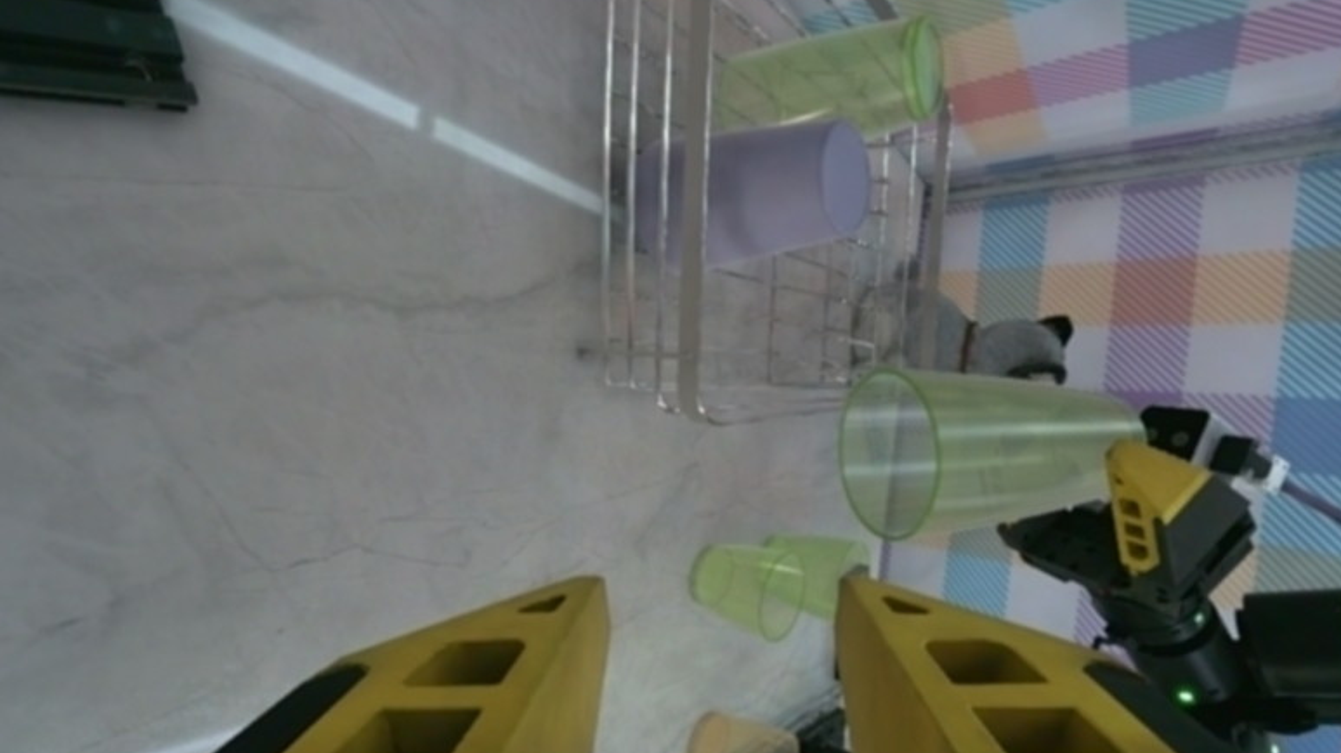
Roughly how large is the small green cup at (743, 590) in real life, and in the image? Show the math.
Actual size ≈ 9.9 cm
Edge pixels: (689, 583), (802, 599)
Size in pixels = √((802 - 689)² + (599 - 583)²) = 114 px
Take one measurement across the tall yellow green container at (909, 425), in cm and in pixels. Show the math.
Actual size ≈ 7.2 cm
Edge pixels: (986, 525), (996, 376)
Size in pixels = √((996 - 986)² + (525 - 376)²) = 149 px
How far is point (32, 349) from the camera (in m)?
0.196
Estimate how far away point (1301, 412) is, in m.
0.686
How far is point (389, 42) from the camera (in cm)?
27.4
